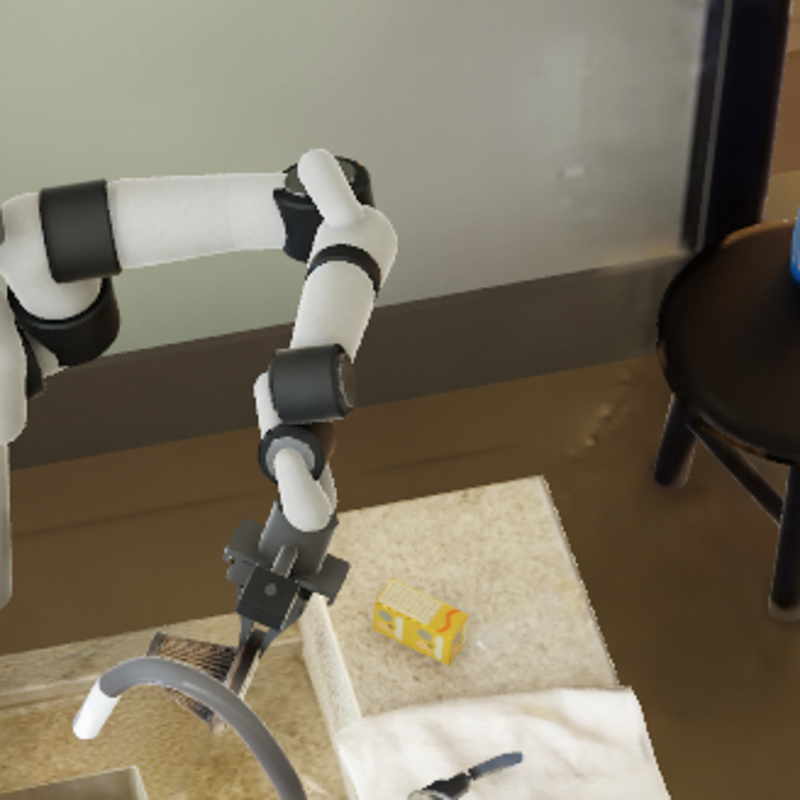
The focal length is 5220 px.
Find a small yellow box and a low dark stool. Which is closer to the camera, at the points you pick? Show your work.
Small yellow box: at (393, 610), depth: about 459.3 cm
Low dark stool: at (759, 357), depth: about 594.7 cm
Comparison: 459.3 < 594.7
Answer: small yellow box
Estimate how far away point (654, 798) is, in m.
4.496
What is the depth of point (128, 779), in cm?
472.3
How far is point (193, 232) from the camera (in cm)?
461.7
